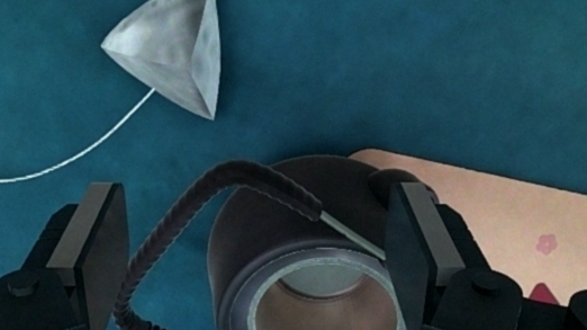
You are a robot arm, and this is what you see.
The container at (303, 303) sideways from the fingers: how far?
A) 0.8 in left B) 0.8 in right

B

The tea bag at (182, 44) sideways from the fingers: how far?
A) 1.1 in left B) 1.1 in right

A

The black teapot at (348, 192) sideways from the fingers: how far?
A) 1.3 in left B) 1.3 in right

B

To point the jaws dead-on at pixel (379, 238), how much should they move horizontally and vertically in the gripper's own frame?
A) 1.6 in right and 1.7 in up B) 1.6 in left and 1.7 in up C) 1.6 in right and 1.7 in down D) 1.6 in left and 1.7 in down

C

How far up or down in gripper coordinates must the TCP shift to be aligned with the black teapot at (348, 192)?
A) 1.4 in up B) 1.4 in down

B

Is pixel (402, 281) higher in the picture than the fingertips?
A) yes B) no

B

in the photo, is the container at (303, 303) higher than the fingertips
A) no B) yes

A

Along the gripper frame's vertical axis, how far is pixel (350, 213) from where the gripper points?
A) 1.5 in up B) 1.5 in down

B

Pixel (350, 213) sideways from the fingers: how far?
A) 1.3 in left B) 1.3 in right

B

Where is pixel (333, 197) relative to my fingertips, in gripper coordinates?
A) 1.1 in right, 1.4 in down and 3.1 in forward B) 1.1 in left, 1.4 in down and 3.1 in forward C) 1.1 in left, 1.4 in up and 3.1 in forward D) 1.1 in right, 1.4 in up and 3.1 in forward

A

